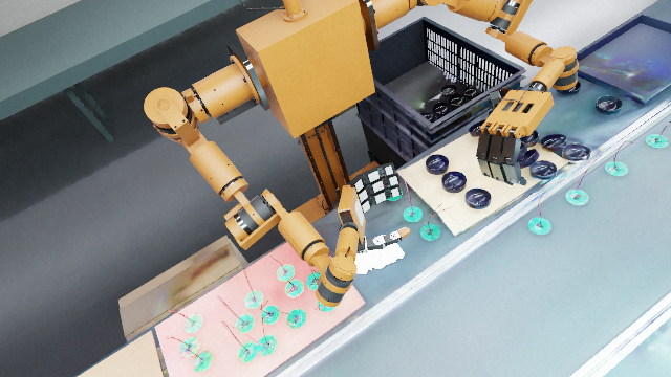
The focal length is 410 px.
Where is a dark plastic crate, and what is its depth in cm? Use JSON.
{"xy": [408, 126], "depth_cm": 160.4}
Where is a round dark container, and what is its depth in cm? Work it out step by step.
Location: (580, 155)
Endpoints: (561, 153), (590, 153)
Apparent span = 590 - 561 = 29 px
Physical span ≈ 8.8 cm
Depth = focal length * physical span / apparent span = 410 * 8.8 / 29 = 124.4 cm
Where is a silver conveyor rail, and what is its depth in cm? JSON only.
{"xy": [372, 315], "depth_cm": 110.6}
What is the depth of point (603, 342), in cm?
94.4
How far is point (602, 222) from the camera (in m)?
1.129
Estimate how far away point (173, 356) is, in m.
1.151
